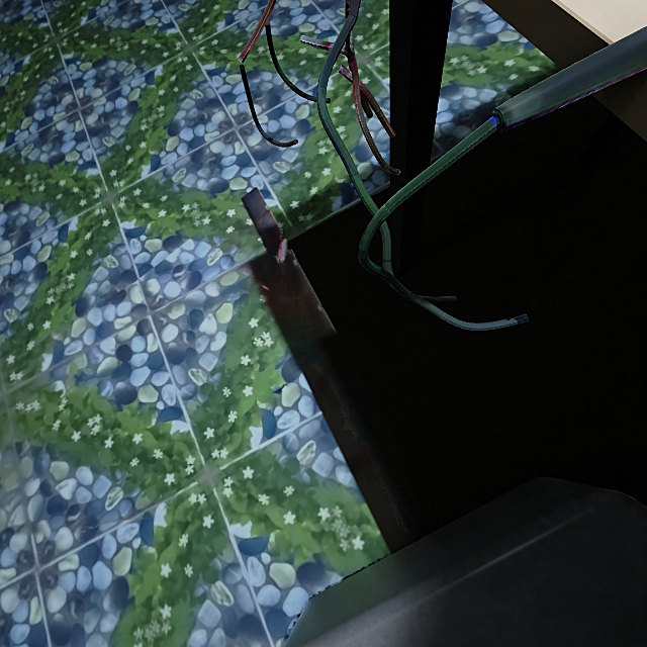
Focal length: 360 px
Question: Need the camera-distance difference: the reddish cords at x=364, y=100 minus the green cord at x=367, y=238. Report lengths in inches. Tell me briefly.
Answer: I'd say 3.7 inches.

Question: Which object lies further away from the lens, the point at x=414, y=268 or the point at x=502, y=571? Tell me briefly.
Answer: The point at x=414, y=268, by depth.

Question: I need to know if the point at x=506, y=18 is closer than 1.7 inches to the camera. (Y/N)
Answer: N.

